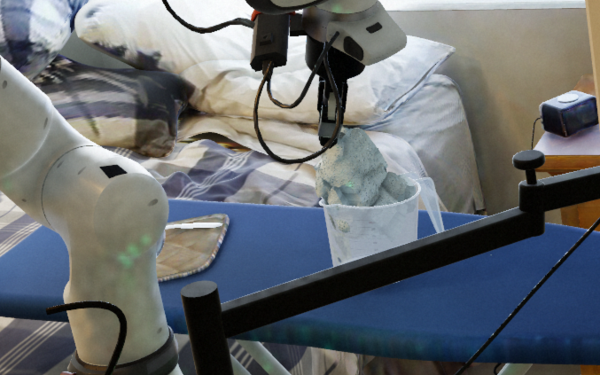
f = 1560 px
Q1. Along the viewing direction, how far away is the clock at (x=564, y=121) (centimeters)? Roughly is fine. Tell me briefly.
A1. Around 303 centimetres.

Q2. Along the viewing direction, how far away is the spot at (x=297, y=230) (centimeters)? Roughly is fine. Tell me briefly.
A2. Around 226 centimetres.

Q3. Along the viewing direction, how far away is the clear plastic measuring jug at (x=365, y=221) (centimeters)? Roughly is fine. Tell me briefly.
A3. Around 196 centimetres.

Q4. Along the viewing direction, how far away is the spot at (x=441, y=28) (centimeters)? Roughly is fine. Tell me briefly.
A4. Around 360 centimetres.

